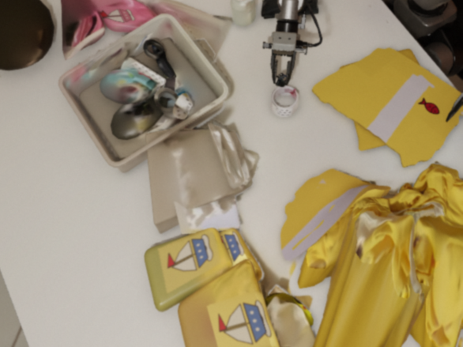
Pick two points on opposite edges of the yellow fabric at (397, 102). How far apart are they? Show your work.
Actual size ≈ 27.4 cm
Edge pixels: (350, 64), (445, 140)
Apparent size = √((445 - 350)² + (140 - 64)²) = 122 px
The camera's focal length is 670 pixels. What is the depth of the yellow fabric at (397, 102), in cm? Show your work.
Depth = focal length · actual size / apparent size = 670 · 27.4 / 122 = 150.5 cm
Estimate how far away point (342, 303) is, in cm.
126.5
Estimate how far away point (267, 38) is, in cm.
167.2
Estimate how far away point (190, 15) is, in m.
1.736
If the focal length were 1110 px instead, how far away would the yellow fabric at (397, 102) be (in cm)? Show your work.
Depth = focal length · actual size / apparent size = 1110 · 27.4 / 122 = 249.3 cm
